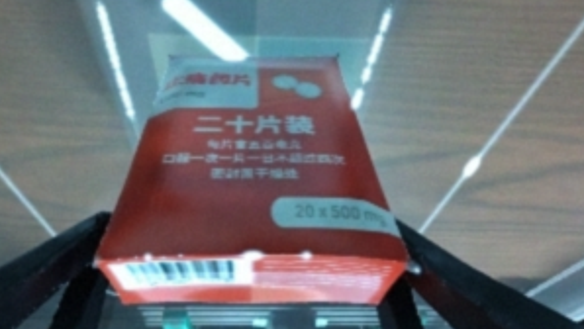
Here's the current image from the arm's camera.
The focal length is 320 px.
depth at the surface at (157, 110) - 94 mm.
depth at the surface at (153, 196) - 71 mm.
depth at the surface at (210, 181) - 76 mm.
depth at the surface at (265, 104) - 96 mm.
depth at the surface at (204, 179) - 76 mm.
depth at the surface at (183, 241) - 69 mm.
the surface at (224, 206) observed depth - 73 mm.
